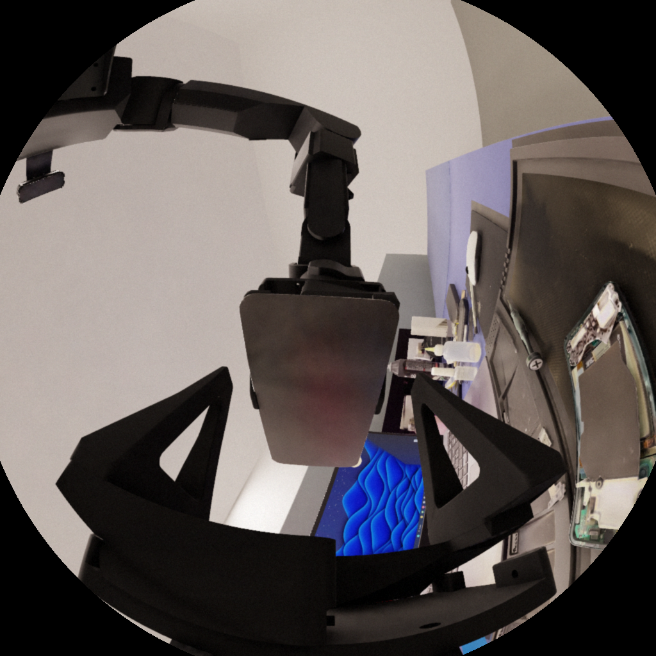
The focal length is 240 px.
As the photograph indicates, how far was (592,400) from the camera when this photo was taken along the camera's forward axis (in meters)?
0.076

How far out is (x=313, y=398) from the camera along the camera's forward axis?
0.124 meters

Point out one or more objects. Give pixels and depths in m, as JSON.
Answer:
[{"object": "dark grey sheet", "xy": [596, 392], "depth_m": 0.074}, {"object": "white dropper bottle", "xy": [450, 350], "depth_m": 0.392}, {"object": "phone back cover", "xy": [296, 368], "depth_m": 0.113}]

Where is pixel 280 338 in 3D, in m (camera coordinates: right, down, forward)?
(-0.020, 0.005, 0.104)

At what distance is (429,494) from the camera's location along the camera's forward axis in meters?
0.080

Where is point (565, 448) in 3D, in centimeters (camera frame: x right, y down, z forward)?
(16.9, 8.5, 9.8)

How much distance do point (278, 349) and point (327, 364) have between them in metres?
0.023

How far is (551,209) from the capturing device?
12.8 cm

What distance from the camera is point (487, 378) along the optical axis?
0.293m

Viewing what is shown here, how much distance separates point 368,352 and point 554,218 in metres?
0.203

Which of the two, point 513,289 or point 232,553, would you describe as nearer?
point 232,553

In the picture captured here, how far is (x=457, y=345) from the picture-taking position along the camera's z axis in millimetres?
390

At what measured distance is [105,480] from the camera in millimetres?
31

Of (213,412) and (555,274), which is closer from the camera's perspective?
(213,412)

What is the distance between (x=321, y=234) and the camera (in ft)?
0.835

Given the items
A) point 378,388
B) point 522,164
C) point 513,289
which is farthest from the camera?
point 513,289

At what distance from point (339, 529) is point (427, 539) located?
165mm

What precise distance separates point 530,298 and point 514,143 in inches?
7.41
